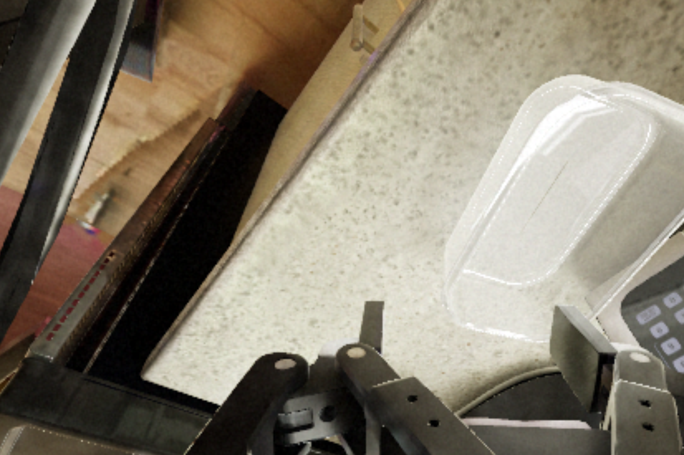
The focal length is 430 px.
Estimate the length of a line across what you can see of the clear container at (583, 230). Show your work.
Real span ≈ 13.3 cm
Edges: (486, 168), (650, 257)
Apparent span = √((650 − 486)² + (257 − 168)²) = 187 px
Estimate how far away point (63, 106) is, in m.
0.040
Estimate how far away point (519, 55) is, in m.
0.270
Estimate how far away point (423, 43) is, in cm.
26.2
